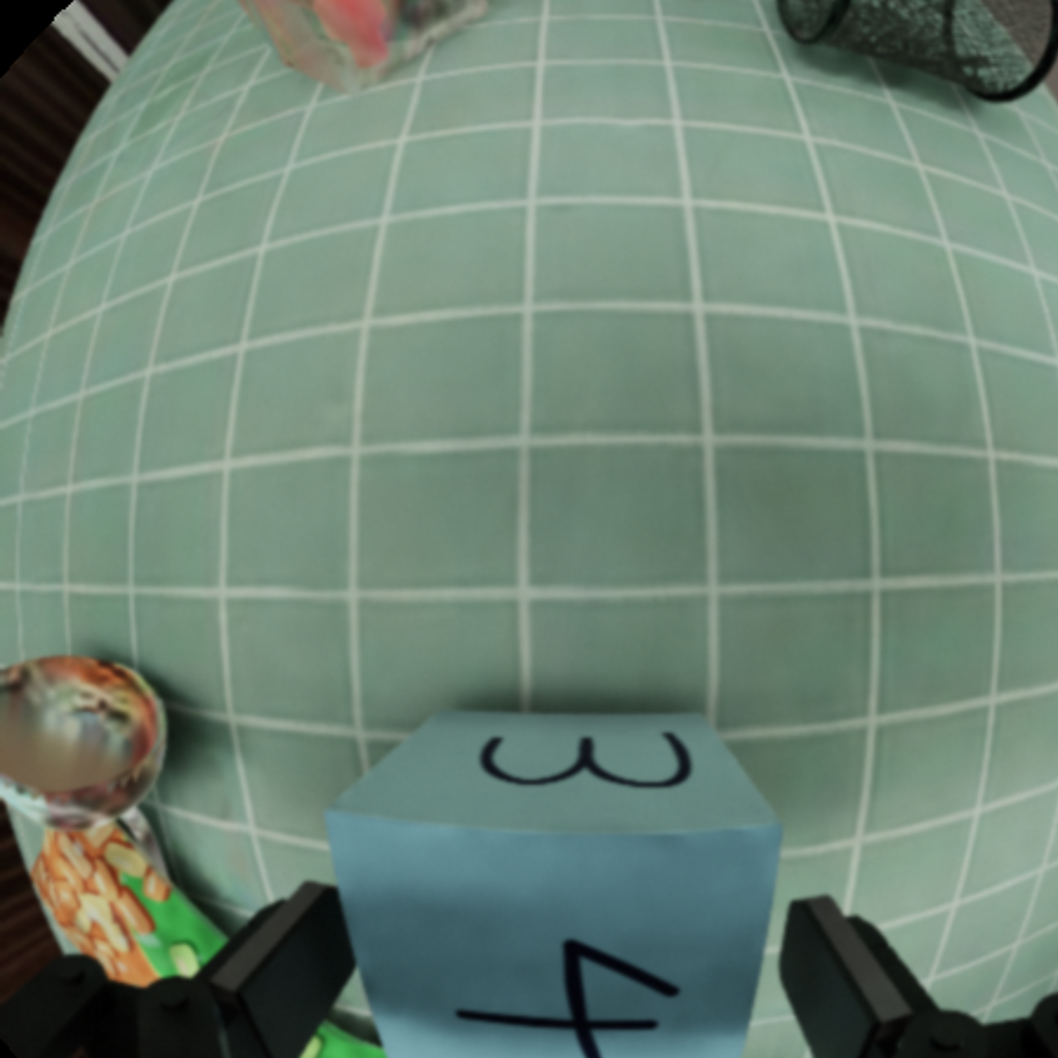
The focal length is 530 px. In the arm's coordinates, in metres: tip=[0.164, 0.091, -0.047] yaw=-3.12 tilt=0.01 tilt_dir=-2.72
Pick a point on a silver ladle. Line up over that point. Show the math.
Silver ladle: pixel (97, 736)
Going straight down, the gripper lands at: (573, 832)
Gap right in the picture ≈ -0.165 m
Gap up in the picture ≈ 0.013 m
Picture right, in the arm's axes = (cos(yaw), sin(yaw)) = (cos(-3.12), sin(-3.12)) = (-1.000, -0.022)
Picture up, in the arm's axes = (-sin(yaw), cos(yaw)) = (0.022, -1.000)
Move = gap right × picture right + gap up × picture up = -0.165 × (-1.000, -0.022) + 0.013 × (0.022, -1.000) = (0.165, -0.009) m
Target = tip + move = (0.164, 0.091) + (0.165, -0.009) = (0.329, 0.082) m
Distance to move = √(0.165² + (-0.009)²) = 0.165 m
Lined up to begin with (within 0.02 m)? 0.165 ≥ 0.02, so no
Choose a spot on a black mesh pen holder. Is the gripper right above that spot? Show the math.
Black mesh pen holder: pixel (837, 15)
Going straight down, the gripper lands at: (573, 832)
Gap right in the picture ≈ 0.090 m
Gap up in the picture ≈ 0.262 m
Picture right, in the arm's axes = (cos(yaw), sin(yaw)) = (cos(-3.12), sin(-3.12)) = (-1.000, -0.022)
Picture up, in the arm's axes = (-sin(yaw), cos(yaw)) = (0.022, -1.000)
Move = gap right × picture right + gap up × picture up = 0.090 × (-1.000, -0.022) + 0.262 × (0.022, -1.000) = (-0.084, -0.264) m
Target = tip + move = (0.164, 0.091) + (-0.084, -0.264) = (0.080, -0.173) m
Distance to move = √((-0.084)² + (-0.264)²) = 0.277 m
Lined up (within 0.02 m)? 0.277 ≥ 0.02, so no
